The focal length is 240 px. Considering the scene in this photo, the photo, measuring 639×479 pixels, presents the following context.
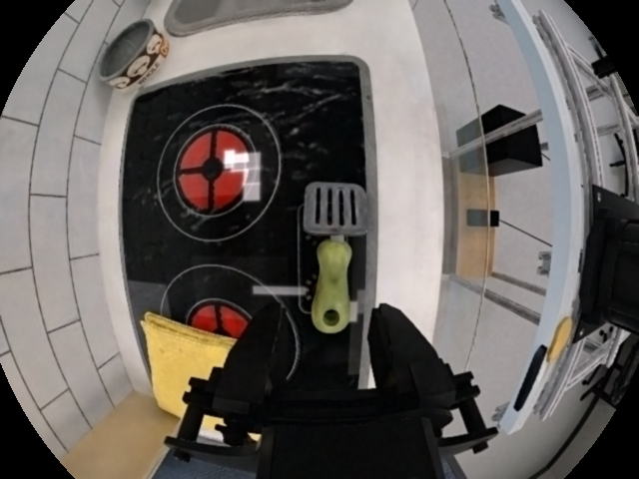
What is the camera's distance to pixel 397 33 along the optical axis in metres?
0.127

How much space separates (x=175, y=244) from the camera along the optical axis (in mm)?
138

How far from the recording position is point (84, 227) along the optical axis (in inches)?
5.00

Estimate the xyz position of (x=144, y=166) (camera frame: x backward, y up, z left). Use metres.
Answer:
(-0.133, 0.054, 0.128)

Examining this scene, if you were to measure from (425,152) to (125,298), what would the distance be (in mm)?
257

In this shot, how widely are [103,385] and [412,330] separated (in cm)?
25.4

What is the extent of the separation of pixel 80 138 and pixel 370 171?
23.3cm

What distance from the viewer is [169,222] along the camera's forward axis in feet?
0.449

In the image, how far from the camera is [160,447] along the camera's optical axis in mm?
102

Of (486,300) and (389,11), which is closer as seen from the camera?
(389,11)

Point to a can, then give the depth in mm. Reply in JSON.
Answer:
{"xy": [131, 53], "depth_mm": 105}

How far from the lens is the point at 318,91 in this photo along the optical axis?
0.423 ft

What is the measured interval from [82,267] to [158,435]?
0.500ft

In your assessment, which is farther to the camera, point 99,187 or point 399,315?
point 99,187

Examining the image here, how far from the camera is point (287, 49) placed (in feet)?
0.426

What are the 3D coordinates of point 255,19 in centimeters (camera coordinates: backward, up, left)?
(-12.5, 17.6, 5.2)

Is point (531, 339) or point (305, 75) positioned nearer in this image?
point (305, 75)

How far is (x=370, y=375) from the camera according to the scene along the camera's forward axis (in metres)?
0.150
